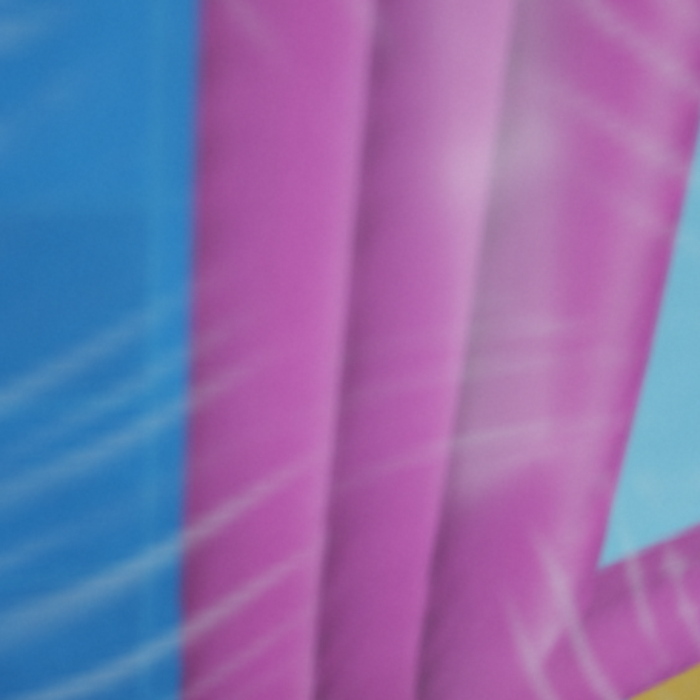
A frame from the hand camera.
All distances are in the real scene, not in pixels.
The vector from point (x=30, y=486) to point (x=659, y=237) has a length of 5.8 cm.
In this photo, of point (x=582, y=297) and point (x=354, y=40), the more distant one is point (x=582, y=297).
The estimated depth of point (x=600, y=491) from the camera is 12.7 cm.
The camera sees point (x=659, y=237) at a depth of 11.6 cm.
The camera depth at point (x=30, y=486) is 9.7 cm.
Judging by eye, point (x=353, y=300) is 10.2 cm from the camera.
